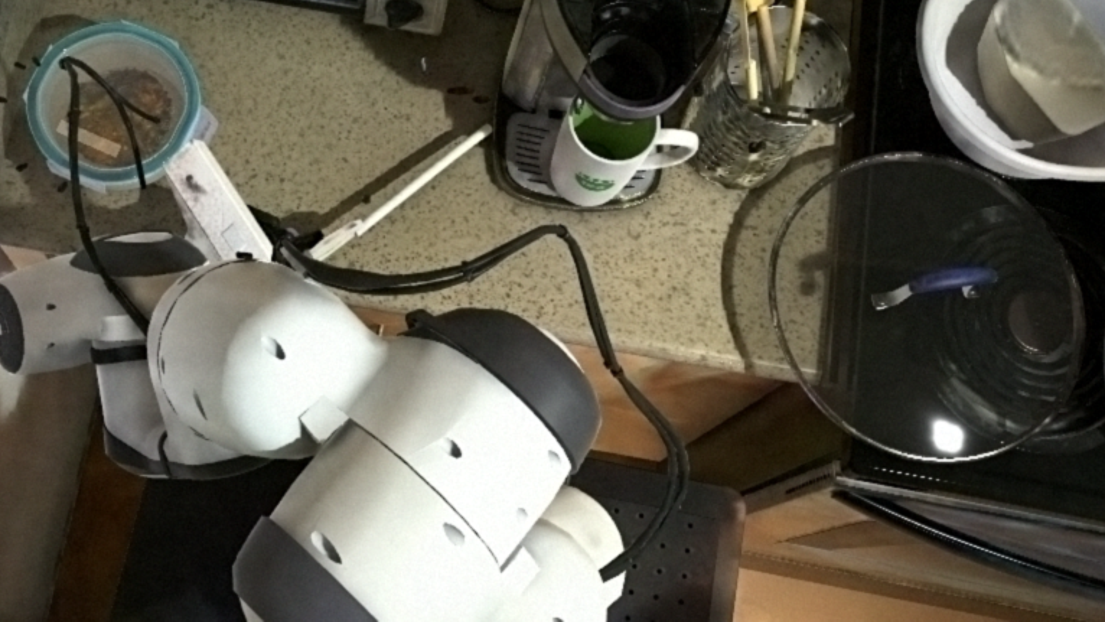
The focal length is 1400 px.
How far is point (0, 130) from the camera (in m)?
1.376
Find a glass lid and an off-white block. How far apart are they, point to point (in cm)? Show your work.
Glass lid: at (961, 341), depth ≈ 130.6 cm
Off-white block: at (1040, 94), depth ≈ 132.8 cm
Offset in the image plane ≈ 24.6 cm
Depth offset = 132.8 − 130.6 = 2.2 cm
Straight-line distance = √(offset in the image plane² + depth offset²) = √(24.6² + 2.2²) = 24.7 cm
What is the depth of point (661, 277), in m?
1.407
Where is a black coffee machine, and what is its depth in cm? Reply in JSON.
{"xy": [657, 20], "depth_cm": 119.1}
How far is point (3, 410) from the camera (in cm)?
164.7
